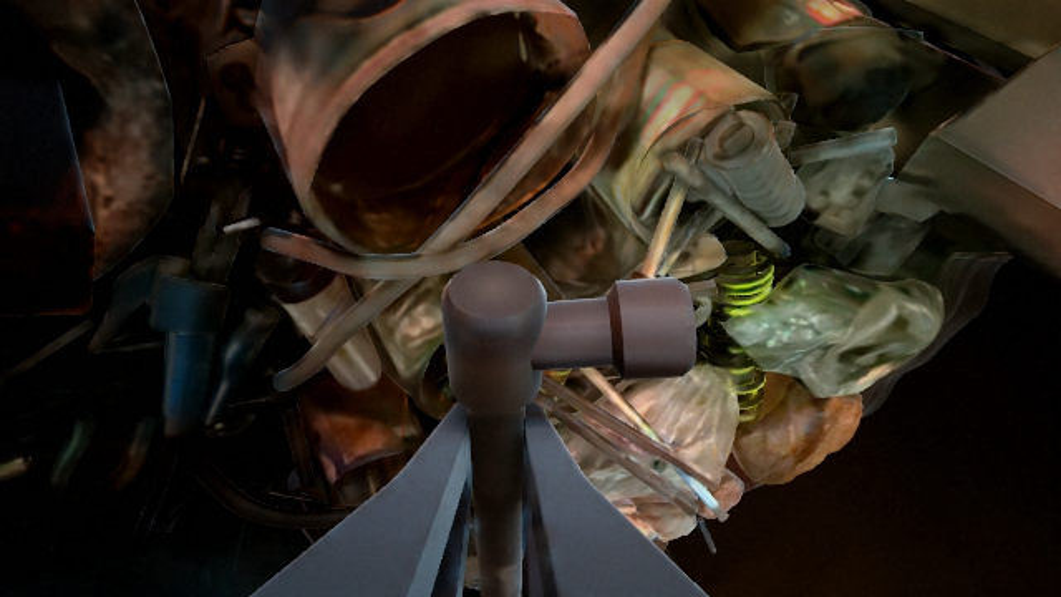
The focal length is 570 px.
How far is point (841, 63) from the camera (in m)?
0.422
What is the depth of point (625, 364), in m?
0.083
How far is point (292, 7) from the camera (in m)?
0.326
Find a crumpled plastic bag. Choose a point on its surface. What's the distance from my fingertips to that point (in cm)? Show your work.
Where the fingertips would meet: pixel (498, 425), depth: about 11.8 cm
Crumpled plastic bag: pixel (826, 347), depth: about 45.9 cm
Forward = object depth - fingertip depth = 45.9 - 11.8 = 34.1 cm
Right of the fingertips: about 24.6 cm
Down from the fingertips: about 1.3 cm
Straight-line distance = sqrt(forward^2 + right^2 + down^2) = sqrt(34.1^2 + 24.6^2 + 1.3^2) = 42.1 cm
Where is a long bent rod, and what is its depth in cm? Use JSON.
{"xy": [539, 135], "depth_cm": 34.2}
